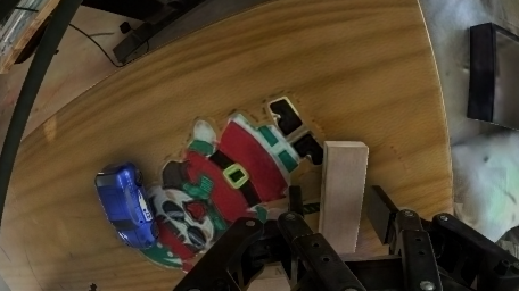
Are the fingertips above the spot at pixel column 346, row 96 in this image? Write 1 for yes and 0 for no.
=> 0
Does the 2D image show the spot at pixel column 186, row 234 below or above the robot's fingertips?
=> below
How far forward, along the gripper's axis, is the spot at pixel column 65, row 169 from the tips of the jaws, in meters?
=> about 0.006 m
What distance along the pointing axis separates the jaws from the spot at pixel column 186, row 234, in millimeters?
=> about 5 mm
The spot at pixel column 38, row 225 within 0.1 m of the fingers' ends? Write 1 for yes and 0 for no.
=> 0
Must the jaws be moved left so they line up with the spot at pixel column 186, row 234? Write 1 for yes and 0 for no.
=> 1
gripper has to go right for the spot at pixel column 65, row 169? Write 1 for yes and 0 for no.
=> 0
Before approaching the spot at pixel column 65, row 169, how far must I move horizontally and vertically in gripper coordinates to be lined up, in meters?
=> 0.212 m left and 0.017 m up
